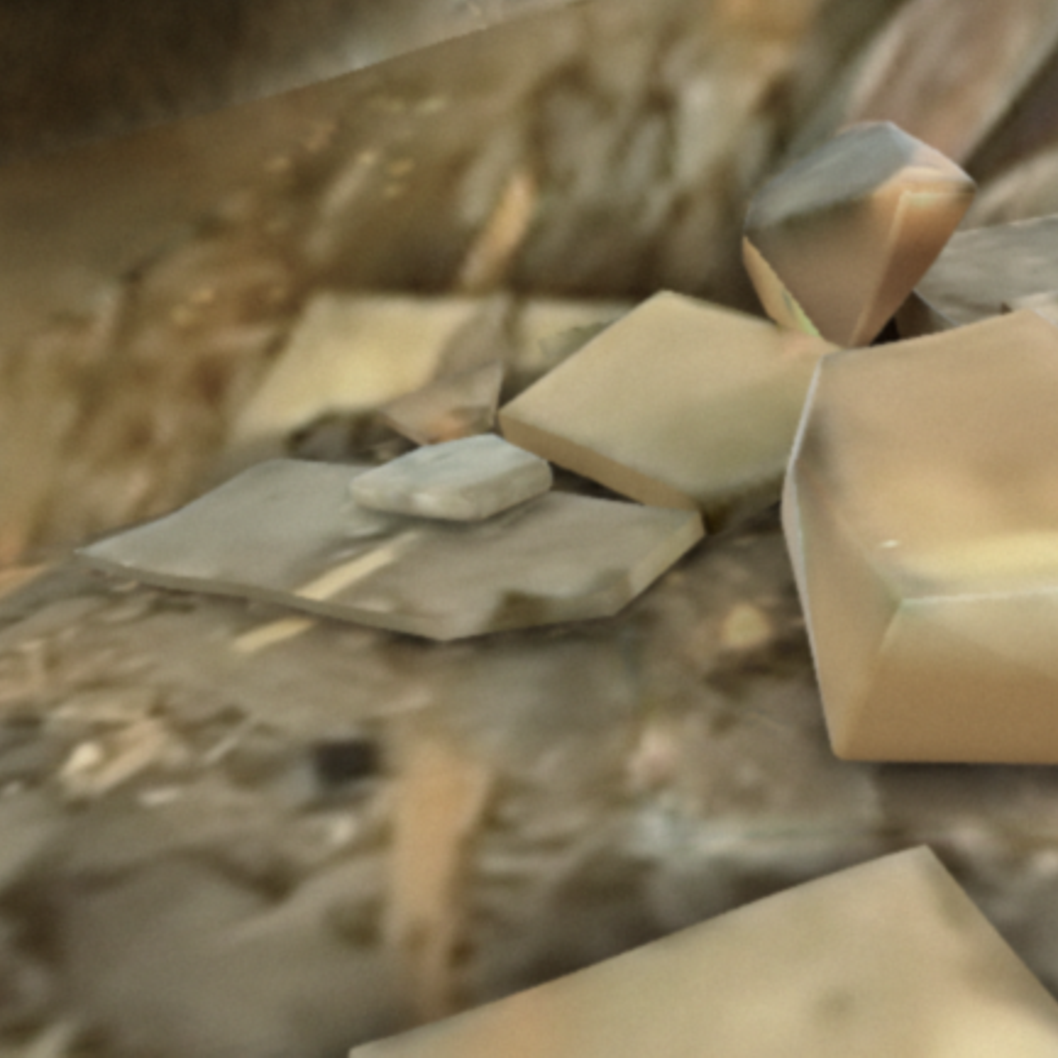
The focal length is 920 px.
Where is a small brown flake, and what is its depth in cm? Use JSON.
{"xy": [436, 421], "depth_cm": 18.2}
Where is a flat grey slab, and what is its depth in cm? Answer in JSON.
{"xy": [311, 546], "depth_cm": 15.1}
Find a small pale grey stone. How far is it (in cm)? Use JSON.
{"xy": [441, 492], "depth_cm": 14.0}
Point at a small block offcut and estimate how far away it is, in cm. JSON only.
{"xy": [924, 477], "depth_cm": 8.3}
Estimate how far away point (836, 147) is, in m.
0.18
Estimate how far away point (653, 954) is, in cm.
6.5
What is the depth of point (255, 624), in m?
0.14
